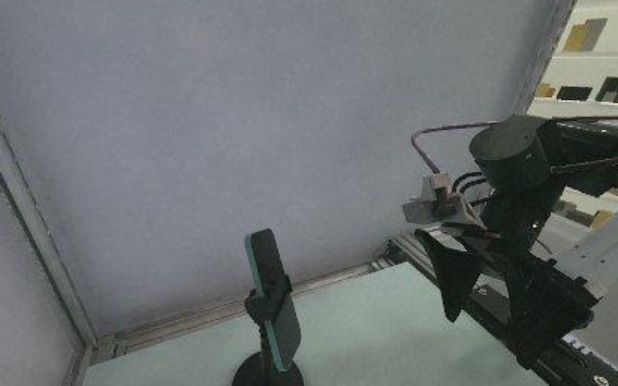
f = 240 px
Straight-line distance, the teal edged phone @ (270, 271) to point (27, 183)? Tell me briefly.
Roughly 34.9 centimetres in a straight line.
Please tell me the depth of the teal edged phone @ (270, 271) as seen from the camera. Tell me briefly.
Depth: 29.9 centimetres.
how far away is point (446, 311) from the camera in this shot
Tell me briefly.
36.1 centimetres from the camera.
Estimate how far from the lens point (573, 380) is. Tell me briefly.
It's about 46.0 centimetres away.
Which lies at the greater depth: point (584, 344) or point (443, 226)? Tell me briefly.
That would be point (584, 344).
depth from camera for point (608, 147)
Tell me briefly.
29.1 centimetres or so.
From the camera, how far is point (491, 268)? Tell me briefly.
33.8 centimetres, roughly.
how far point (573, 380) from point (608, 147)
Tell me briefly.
Looks like 39.3 centimetres.
